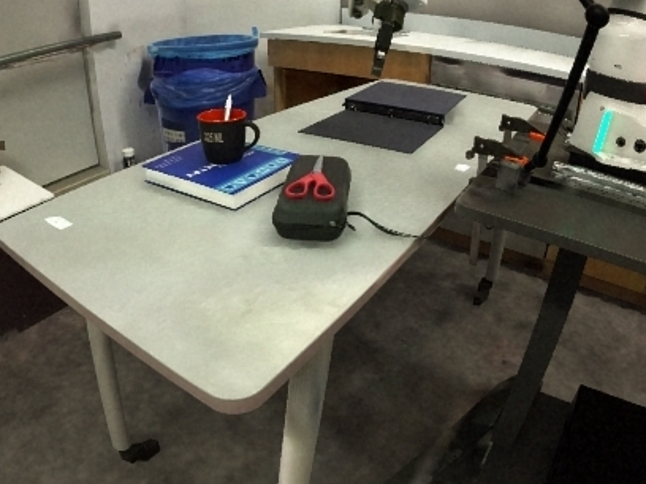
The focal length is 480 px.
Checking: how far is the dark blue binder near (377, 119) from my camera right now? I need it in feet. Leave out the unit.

4.1

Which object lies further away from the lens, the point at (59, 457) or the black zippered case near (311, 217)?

point at (59, 457)

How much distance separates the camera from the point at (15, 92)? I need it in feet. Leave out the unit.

6.2

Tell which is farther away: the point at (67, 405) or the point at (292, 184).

point at (67, 405)

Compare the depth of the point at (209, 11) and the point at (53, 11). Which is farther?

point at (209, 11)

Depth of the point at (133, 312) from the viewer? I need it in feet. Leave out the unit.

1.8

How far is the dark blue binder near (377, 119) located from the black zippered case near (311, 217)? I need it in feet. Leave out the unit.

2.2

